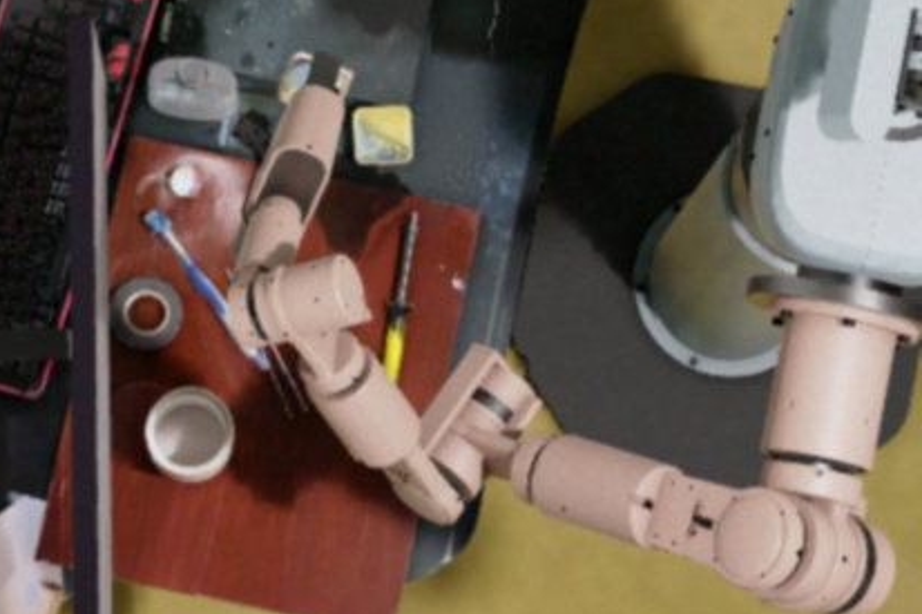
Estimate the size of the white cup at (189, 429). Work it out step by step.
Physical span ≈ 9.0 cm
Edges: (189, 386), (189, 481)
Span in pixels = 481 − 386 = 95 px
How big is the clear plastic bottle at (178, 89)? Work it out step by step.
Physical span ≈ 8.5 cm
Edges: (147, 89), (236, 89)
Span in pixels = 236 − 147 = 89 px
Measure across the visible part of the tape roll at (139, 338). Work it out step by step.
Physical span ≈ 7.0 cm
Edges: (146, 276), (146, 350)
Span in pixels = 350 − 276 = 74 px
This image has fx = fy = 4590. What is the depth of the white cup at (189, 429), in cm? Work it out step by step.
Distance = focal length × physical span / span in pixels = 4590 × 9.0 / 95 = 434.8 cm
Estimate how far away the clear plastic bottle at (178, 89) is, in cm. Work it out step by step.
Distance = focal length × physical span / span in pixels = 4590 × 8.5 / 89 = 438.4 cm
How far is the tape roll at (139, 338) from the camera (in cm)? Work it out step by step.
Distance = focal length × physical span / span in pixels = 4590 × 7.0 / 74 = 434.2 cm
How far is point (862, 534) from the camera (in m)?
3.829
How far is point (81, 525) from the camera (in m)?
3.953
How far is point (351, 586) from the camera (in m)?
4.341
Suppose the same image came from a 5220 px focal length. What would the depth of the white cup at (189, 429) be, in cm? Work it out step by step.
Distance = focal length × physical span / span in pixels = 5220 × 9.0 / 95 = 494.5 cm
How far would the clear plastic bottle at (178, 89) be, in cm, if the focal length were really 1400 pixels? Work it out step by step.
Distance = focal length × physical span / span in pixels = 1400 × 8.5 / 89 = 133.7 cm
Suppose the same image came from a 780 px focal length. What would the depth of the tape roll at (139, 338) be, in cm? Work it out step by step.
Distance = focal length × physical span / span in pixels = 780 × 7.0 / 74 = 73.8 cm
